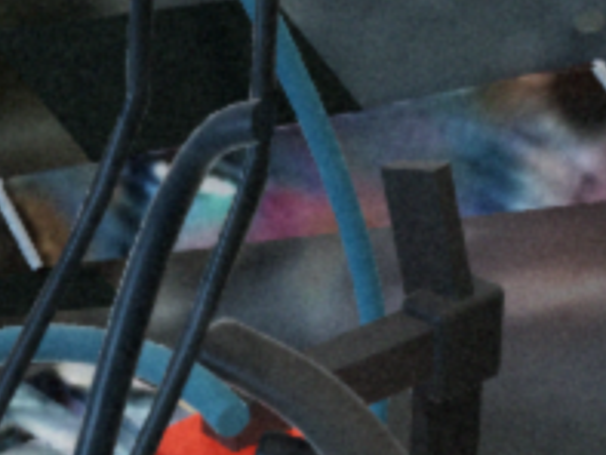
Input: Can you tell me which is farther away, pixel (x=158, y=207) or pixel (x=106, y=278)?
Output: pixel (x=106, y=278)
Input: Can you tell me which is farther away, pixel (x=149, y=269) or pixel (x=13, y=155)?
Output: pixel (x=13, y=155)
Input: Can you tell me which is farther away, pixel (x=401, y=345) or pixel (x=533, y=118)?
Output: pixel (x=533, y=118)
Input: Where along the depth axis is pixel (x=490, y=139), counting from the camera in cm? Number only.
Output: 117.5
